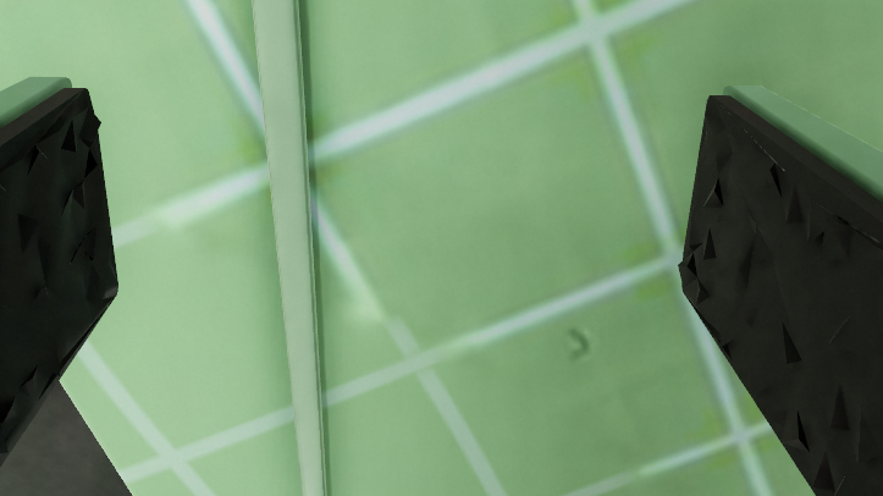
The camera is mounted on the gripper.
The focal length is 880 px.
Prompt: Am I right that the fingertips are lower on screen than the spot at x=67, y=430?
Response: No

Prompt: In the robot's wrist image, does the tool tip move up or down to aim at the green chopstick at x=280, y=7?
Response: Up

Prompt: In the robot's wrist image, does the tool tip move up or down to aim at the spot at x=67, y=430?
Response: Down

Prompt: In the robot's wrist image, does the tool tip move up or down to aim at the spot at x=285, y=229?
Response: Down

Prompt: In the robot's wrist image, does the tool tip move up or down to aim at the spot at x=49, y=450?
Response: Down

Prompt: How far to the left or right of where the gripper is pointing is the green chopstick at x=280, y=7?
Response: 1.6 cm to the left

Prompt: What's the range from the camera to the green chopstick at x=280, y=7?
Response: Approximately 11.8 cm

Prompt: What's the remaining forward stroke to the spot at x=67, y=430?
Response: Approximately 19.7 cm

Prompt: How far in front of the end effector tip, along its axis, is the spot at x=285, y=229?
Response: Approximately 3.7 cm

